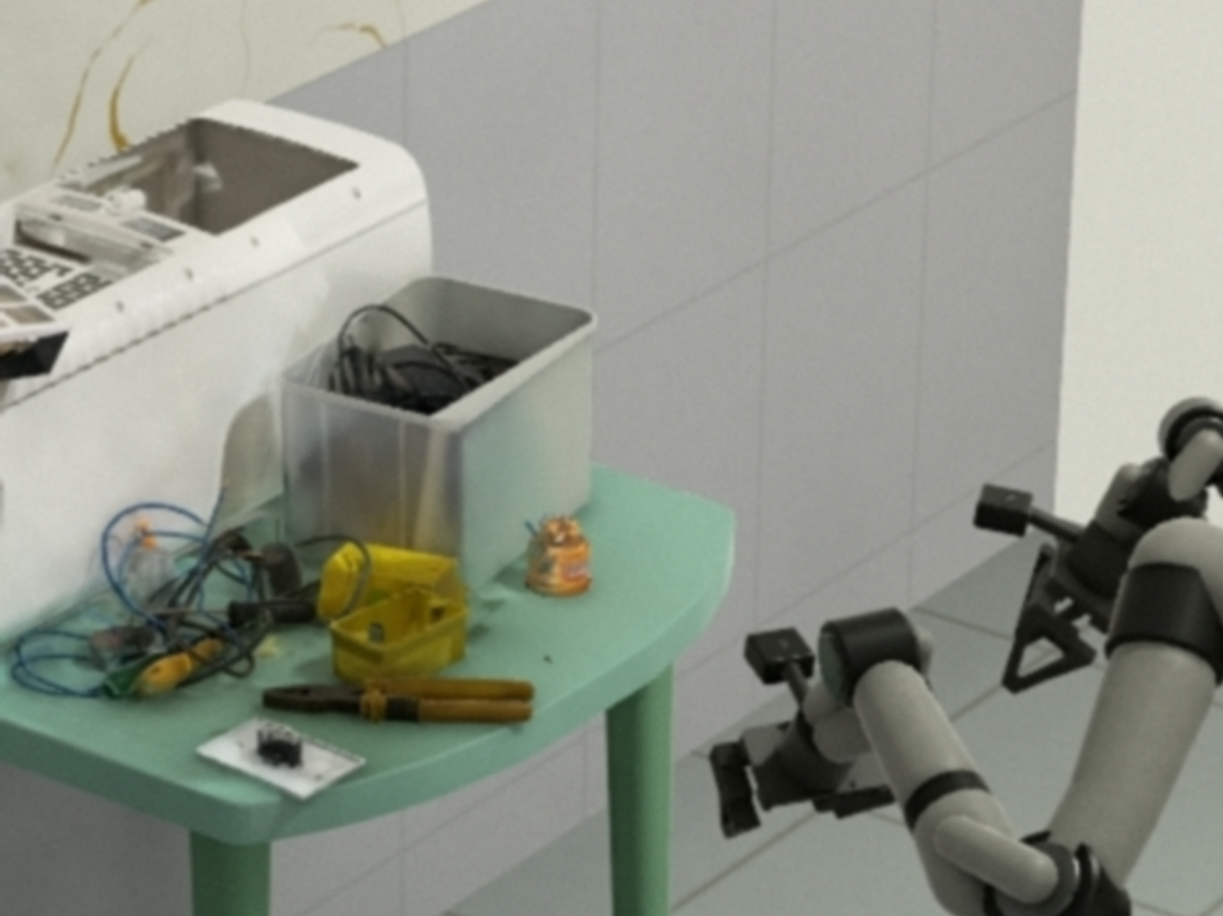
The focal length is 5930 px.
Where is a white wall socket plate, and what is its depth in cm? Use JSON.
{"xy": [324, 764], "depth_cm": 476.5}
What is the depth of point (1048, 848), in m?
4.085
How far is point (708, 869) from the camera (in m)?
6.235
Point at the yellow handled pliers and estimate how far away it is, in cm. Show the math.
Position in the image: (424, 690)
Edge pixels: (263, 698), (530, 698)
Size in pixels = 530 - 263 = 267 px
Real size ≈ 21.9 cm
Depth = focal length × real size / size in pixels = 5930 × 21.9 / 267 = 486.4 cm
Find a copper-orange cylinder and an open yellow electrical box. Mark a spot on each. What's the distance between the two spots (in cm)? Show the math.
Copper-orange cylinder: at (545, 554), depth ≈ 504.6 cm
Open yellow electrical box: at (406, 625), depth ≈ 496.4 cm
Gap across the image ≈ 12.7 cm
Depth gap = 504.6 - 496.4 = 8.2 cm
Distance = √(gap across the image² + depth gap²) = √(12.7² + 8.2²) = 15.1 cm
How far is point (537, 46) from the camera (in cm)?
585.1
